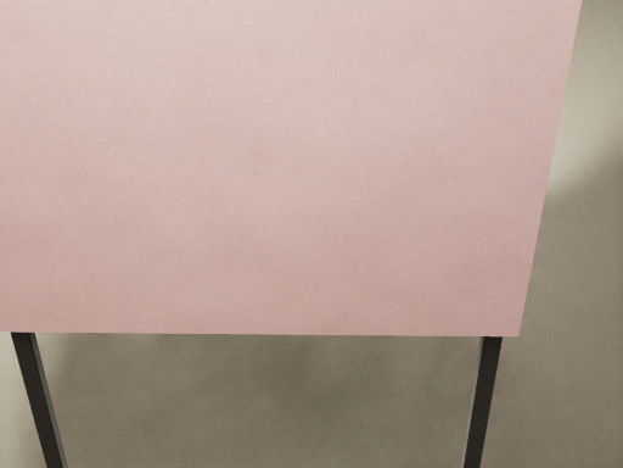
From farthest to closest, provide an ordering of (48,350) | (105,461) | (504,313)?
(48,350) → (105,461) → (504,313)

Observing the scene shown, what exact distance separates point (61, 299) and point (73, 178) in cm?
26.0

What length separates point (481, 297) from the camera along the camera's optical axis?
1.925 meters

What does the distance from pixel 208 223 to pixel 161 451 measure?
973 mm

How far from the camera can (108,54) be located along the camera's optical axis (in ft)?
5.234

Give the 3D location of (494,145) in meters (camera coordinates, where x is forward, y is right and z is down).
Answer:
(1.700, 0.243, -0.117)

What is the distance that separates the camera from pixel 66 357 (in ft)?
9.255

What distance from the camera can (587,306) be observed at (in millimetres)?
2923

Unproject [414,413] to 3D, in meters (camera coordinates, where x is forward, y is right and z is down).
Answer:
(2.719, 0.218, 0.381)

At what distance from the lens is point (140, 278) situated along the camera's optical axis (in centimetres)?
190.2

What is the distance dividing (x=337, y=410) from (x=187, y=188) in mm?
1080

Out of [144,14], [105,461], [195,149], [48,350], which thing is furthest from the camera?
[48,350]

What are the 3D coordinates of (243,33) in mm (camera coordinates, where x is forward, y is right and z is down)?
(1569, -83, -245)

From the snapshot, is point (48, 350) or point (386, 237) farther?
point (48, 350)

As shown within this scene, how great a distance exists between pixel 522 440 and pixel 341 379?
408mm

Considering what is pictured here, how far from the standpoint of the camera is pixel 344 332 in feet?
6.522

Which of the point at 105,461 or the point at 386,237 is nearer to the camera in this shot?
the point at 386,237

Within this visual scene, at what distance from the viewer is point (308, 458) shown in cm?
264.1

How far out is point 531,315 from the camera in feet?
9.534

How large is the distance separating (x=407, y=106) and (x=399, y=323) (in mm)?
439

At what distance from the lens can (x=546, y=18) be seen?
1548 millimetres

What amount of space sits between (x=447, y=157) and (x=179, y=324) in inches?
20.70
